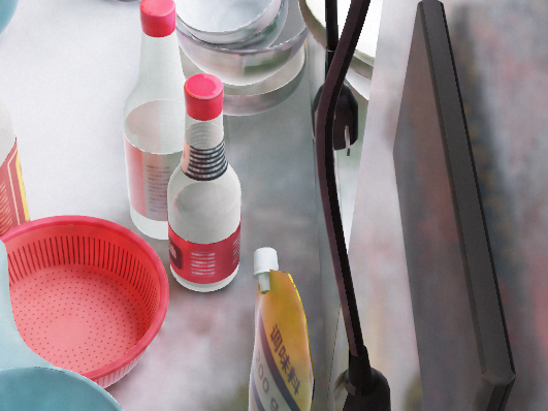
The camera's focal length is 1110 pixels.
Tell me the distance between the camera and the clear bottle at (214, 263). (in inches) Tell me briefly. Maybe 37.1 inches.
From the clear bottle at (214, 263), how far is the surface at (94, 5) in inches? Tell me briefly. ~17.1 inches
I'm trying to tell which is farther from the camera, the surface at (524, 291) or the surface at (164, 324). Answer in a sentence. My answer is the surface at (164, 324).
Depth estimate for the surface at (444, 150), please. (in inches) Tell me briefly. Close to 14.6 inches.
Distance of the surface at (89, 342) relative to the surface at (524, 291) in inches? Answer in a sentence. It comes to 26.3 inches.
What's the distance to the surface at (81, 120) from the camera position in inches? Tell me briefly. Roughly 43.9 inches.
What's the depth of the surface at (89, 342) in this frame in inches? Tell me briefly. Roughly 36.6 inches from the viewpoint.
